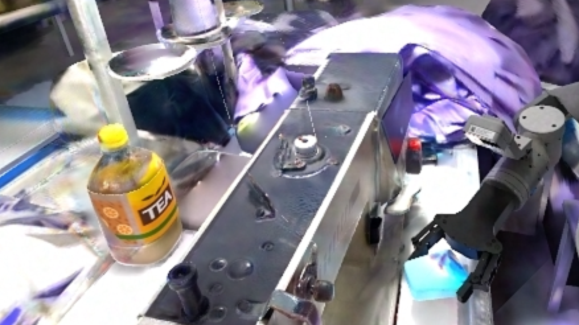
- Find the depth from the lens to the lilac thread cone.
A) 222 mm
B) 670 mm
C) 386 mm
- B) 670 mm
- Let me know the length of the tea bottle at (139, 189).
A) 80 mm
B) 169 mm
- B) 169 mm
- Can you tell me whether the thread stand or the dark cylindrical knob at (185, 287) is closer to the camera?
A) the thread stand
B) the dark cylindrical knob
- B) the dark cylindrical knob
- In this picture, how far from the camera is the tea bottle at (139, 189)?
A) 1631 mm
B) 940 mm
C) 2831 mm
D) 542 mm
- D) 542 mm
